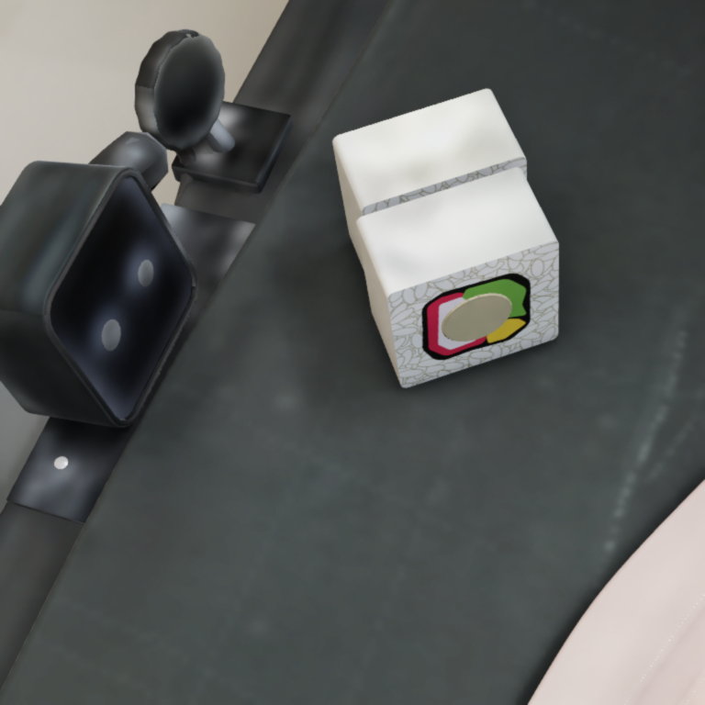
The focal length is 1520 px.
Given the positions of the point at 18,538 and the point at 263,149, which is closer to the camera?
the point at 18,538

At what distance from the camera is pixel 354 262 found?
1.179 feet

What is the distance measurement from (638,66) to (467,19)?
0.047 meters

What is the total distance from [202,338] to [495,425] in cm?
7.1

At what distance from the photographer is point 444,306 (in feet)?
1.041

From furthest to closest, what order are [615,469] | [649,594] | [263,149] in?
[263,149]
[615,469]
[649,594]

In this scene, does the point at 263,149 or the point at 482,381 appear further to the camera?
the point at 263,149

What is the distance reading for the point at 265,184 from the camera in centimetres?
37.7

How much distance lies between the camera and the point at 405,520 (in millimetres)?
321

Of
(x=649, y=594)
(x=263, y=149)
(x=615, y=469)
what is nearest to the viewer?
(x=649, y=594)

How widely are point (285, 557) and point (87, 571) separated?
0.138 ft

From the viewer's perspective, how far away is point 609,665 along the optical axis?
286mm

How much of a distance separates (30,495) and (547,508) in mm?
113

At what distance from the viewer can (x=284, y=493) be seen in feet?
1.076

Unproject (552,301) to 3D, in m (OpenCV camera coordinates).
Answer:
(0.043, -0.011, 0.328)

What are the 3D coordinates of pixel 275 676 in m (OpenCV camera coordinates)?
(-0.015, 0.065, 0.306)

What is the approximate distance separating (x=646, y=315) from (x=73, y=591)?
139mm

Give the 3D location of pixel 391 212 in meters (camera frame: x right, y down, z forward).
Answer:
(0.008, -0.029, 0.319)

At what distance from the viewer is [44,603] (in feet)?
1.048

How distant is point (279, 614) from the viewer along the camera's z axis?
0.313 m

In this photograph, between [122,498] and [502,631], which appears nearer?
[502,631]

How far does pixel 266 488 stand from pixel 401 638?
46mm

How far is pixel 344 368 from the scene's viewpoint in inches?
13.53
